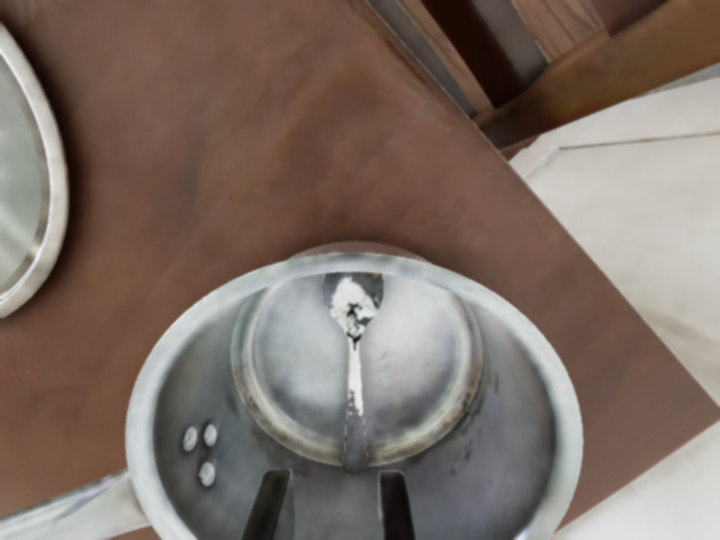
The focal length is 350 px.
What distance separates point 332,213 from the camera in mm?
179

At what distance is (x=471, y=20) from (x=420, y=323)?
17.3cm

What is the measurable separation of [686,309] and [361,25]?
33.7 centimetres

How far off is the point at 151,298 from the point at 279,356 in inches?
3.02

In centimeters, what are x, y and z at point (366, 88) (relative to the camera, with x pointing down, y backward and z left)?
(-8.4, -16.3, -0.3)

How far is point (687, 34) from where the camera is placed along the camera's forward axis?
0.371 feet

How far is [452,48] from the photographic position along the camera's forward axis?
0.829m

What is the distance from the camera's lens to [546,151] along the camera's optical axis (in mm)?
750

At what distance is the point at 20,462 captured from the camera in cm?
22.3

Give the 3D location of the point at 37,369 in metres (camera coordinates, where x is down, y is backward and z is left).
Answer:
(0.058, -0.204, 0.188)

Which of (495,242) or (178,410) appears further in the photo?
(495,242)

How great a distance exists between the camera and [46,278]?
18.9 centimetres

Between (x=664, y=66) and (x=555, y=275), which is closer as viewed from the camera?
(x=664, y=66)

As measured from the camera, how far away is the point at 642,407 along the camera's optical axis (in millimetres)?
210

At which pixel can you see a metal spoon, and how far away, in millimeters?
(354, 291), 181 millimeters

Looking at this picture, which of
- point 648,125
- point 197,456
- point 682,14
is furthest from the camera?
point 648,125

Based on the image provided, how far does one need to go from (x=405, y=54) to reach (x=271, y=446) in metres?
0.210

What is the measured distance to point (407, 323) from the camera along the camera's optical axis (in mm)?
188
